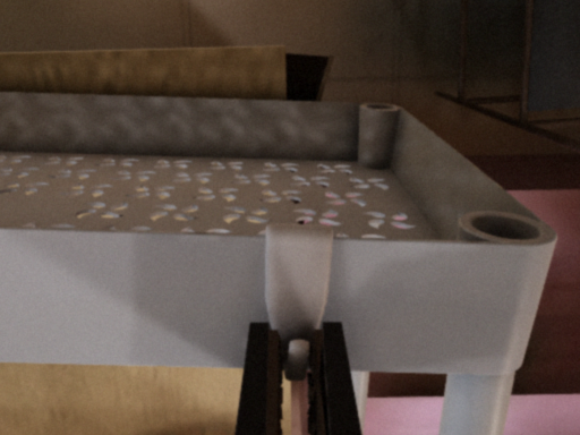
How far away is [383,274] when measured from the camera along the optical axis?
0.129 meters

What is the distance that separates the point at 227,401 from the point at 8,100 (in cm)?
23.2

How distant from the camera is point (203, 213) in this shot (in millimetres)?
226

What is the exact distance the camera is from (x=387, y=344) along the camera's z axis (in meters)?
0.137

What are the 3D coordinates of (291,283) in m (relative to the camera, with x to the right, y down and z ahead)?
(0.000, 0.015, 0.127)

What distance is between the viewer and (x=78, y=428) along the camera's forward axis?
0.384m

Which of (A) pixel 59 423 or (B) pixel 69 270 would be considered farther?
(A) pixel 59 423

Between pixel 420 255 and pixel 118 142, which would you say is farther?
pixel 118 142

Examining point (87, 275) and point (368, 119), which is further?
point (368, 119)

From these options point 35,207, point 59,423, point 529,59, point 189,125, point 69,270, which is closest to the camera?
point 69,270

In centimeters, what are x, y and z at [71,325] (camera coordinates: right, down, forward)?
(-5.2, 2.6, 13.3)

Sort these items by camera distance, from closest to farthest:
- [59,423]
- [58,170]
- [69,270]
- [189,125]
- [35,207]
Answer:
[69,270] → [35,207] → [58,170] → [189,125] → [59,423]

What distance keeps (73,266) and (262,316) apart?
4.5 centimetres

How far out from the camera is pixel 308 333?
0.430 ft

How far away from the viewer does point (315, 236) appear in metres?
0.124

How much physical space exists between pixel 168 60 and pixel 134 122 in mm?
39

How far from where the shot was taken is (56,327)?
0.133 m

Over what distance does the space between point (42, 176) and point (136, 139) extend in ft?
0.199

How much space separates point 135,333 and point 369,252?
0.193 feet

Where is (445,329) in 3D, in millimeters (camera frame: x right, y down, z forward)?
(37, 27, 136)

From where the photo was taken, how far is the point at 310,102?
1.011 ft

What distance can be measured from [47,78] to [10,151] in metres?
0.045

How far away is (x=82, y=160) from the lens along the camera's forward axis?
0.298m
